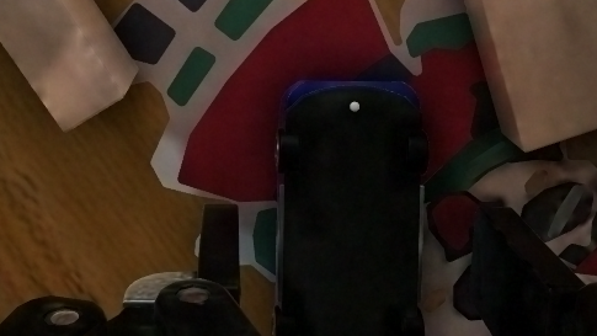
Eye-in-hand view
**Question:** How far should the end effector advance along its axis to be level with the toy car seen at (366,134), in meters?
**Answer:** The toy car seen at (366,134): 0.008 meters.

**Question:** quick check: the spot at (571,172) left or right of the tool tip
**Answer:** Pretty sure it's right.

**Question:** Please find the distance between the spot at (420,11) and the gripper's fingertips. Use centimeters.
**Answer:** About 5.3 centimeters.

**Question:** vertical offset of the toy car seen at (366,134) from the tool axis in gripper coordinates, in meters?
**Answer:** For the arm to point straight at the toy car seen at (366,134), its up/down shift in the gripper frame is 0.022 meters up.

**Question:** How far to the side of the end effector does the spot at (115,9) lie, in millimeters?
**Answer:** Roughly 51 millimeters to the left for the spot at (115,9).

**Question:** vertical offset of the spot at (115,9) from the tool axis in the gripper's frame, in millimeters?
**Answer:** For the arm to point straight at the spot at (115,9), its up/down shift in the gripper frame is 47 millimeters up.

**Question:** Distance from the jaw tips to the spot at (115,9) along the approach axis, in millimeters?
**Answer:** 20 millimeters more.

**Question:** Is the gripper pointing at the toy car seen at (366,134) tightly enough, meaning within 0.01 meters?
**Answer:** No

